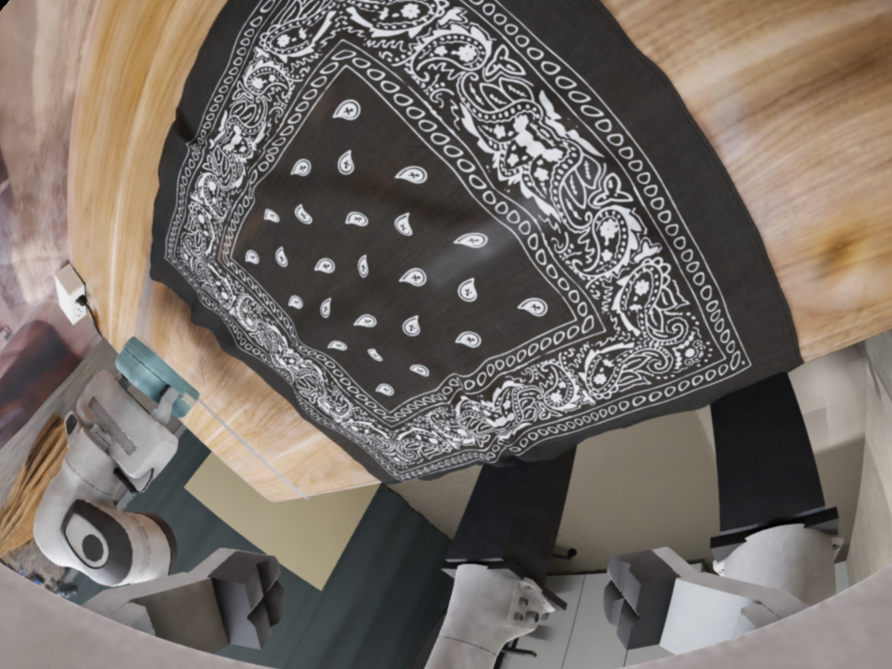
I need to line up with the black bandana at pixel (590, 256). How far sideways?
That's 92 millimetres right.
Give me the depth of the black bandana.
The camera is 240 millimetres from the black bandana.
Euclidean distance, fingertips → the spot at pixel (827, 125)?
Estimated at 300 millimetres.
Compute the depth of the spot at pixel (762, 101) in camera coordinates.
Roughly 139 millimetres.
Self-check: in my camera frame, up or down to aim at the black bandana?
Shift up, then it points at the black bandana.
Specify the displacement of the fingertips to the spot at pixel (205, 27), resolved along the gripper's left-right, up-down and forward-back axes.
205 millimetres left, 344 millimetres up and 132 millimetres forward, relative to the hand.
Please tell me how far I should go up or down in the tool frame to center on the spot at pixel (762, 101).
That's 205 millimetres up, gripper frame.
